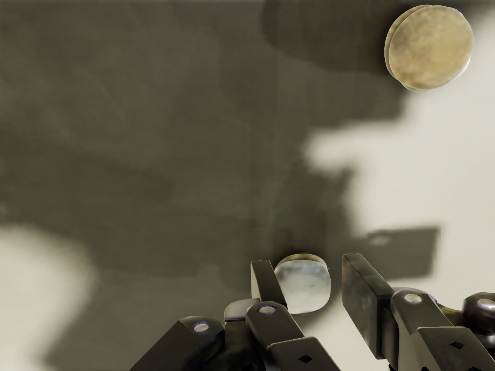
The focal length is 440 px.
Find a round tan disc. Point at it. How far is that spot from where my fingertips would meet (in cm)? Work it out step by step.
Where the fingertips would meet: pixel (305, 281), depth ≈ 17.1 cm
Round tan disc: pixel (421, 54), depth ≈ 12.7 cm
Forward = object depth - fingertip depth = 12.7 - 17.1 = -4.4 cm
Right of the fingertips ≈ 2.7 cm
Down from the fingertips ≈ -7.5 cm
Total distance = √(forward² + right² + down²) = √((-4.4)² + 2.7² + (-7.5)²) = 9.1 cm
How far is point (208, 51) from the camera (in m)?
0.145
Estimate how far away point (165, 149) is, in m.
0.158
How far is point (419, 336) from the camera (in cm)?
10.3
